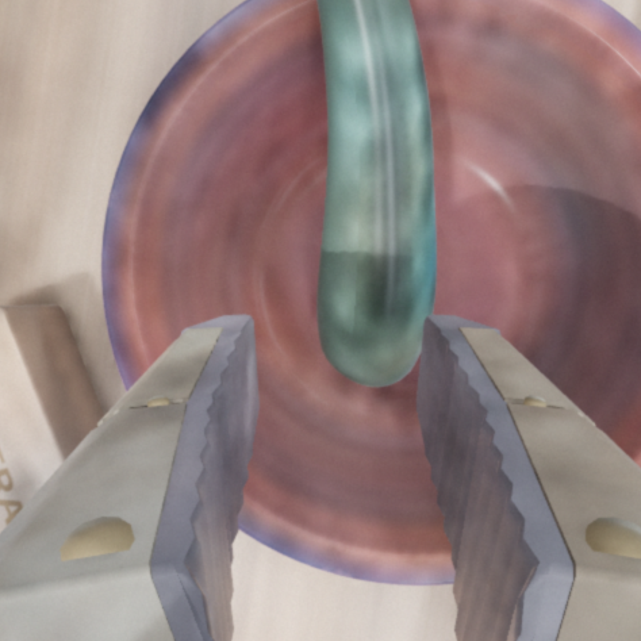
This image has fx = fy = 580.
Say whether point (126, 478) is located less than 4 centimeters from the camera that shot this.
no
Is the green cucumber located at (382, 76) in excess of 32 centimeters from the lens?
no
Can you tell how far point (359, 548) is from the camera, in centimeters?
Point (359, 548) sits 15.4 centimeters from the camera.
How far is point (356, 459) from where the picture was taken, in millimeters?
Point (356, 459) is at a depth of 185 millimeters.
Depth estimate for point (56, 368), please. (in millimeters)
From the viewpoint of this photo, point (56, 368) is 194 millimeters away.
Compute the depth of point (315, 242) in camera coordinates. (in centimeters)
The depth of point (315, 242) is 20.4 centimeters.
